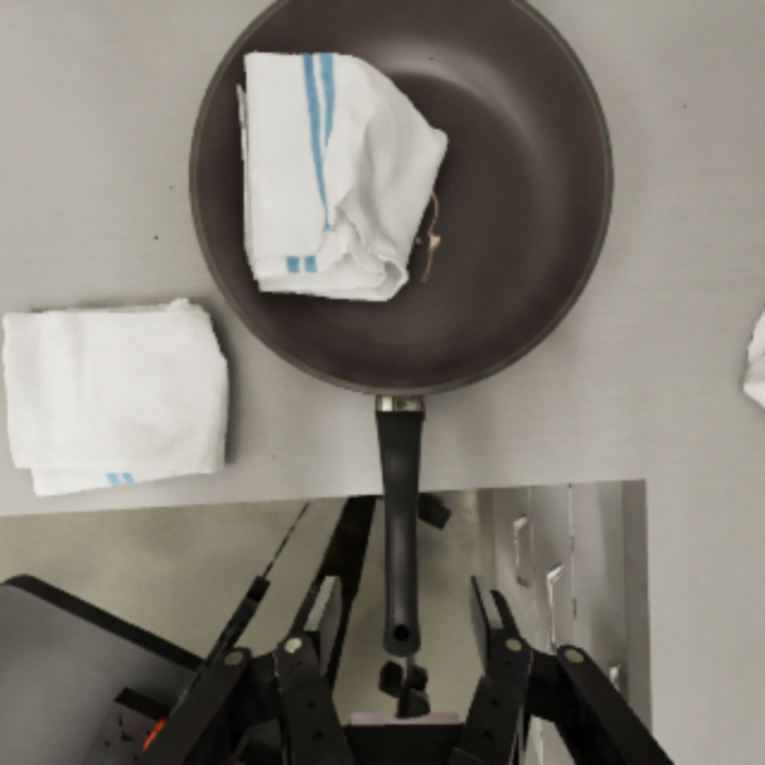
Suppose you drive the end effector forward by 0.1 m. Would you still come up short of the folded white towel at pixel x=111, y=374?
yes
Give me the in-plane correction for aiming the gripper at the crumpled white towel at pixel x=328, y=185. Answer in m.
left 0.051 m, up 0.226 m
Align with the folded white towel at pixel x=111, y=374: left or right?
left
